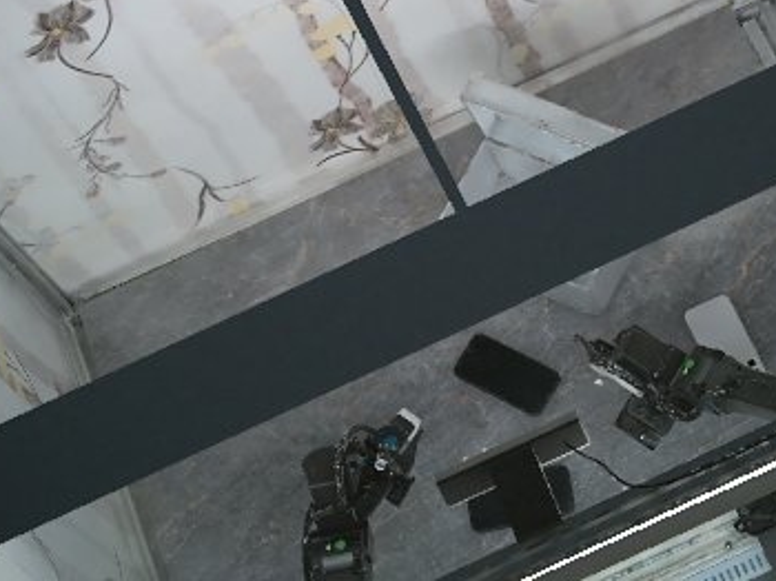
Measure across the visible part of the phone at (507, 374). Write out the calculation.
True size ~ 14.9 cm
Opposite edges: (463, 352), (551, 396)
Size in the image = sqrt((551 - 463)**2 + (396 - 352)**2) = 98 px
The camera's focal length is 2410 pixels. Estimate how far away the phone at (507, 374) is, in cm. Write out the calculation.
Depth = focal length * true size / size in the image = 2410 * 14.9 / 98 = 366.4 cm
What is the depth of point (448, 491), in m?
2.467
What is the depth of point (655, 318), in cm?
349.3
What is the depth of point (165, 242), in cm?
374.1
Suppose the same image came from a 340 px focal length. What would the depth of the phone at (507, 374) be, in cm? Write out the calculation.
Depth = focal length * true size / size in the image = 340 * 14.9 / 98 = 51.7 cm
